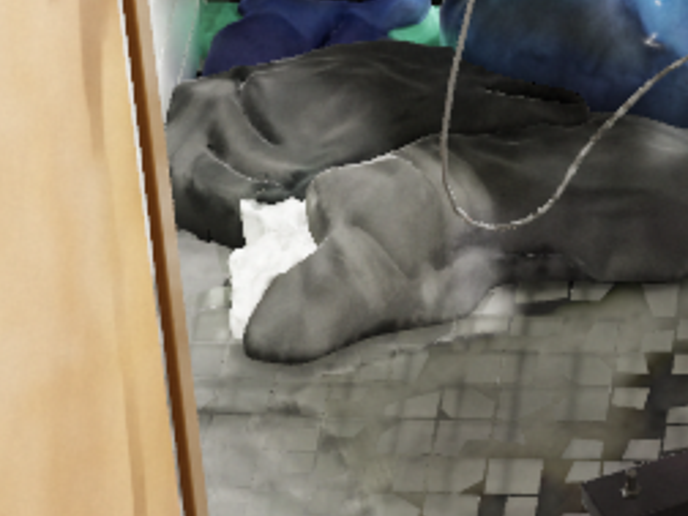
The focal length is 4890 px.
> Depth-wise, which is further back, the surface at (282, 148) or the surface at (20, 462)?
From the camera's viewpoint, the farther of the surface at (282, 148) and the surface at (20, 462) is the surface at (282, 148).
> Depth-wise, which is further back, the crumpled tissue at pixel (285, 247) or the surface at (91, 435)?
From the camera's viewpoint, the farther of the crumpled tissue at pixel (285, 247) and the surface at (91, 435) is the crumpled tissue at pixel (285, 247).
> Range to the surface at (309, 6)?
Relative to the camera, the surface at (309, 6) sits at a depth of 4.82 m.
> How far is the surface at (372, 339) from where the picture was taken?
From the lens, the surface at (372, 339) is about 4.47 m away.
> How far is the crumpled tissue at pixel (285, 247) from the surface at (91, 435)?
The Euclidean distance from the crumpled tissue at pixel (285, 247) to the surface at (91, 435) measures 0.92 m.
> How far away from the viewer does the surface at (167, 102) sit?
The surface at (167, 102) is at a depth of 4.66 m.
